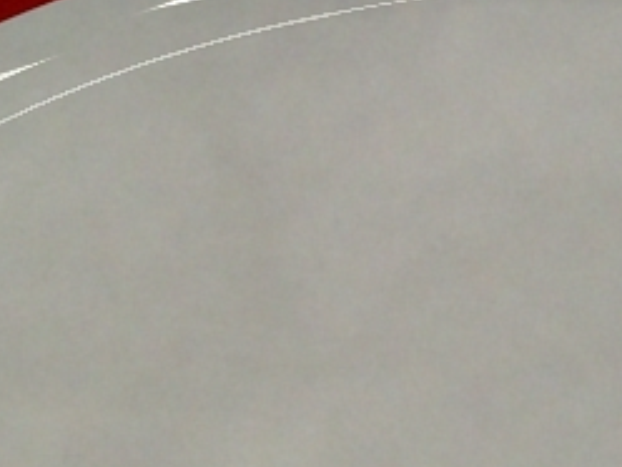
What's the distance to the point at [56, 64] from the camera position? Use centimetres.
Approximately 32.4 centimetres
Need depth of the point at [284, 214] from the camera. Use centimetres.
Approximately 29.4 centimetres
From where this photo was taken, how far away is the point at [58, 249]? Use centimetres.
Approximately 29.4 centimetres
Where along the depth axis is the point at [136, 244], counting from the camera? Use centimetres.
Approximately 29.3 centimetres
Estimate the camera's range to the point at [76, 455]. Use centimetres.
Approximately 26.4 centimetres
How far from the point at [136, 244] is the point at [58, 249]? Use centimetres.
Approximately 0.7 centimetres
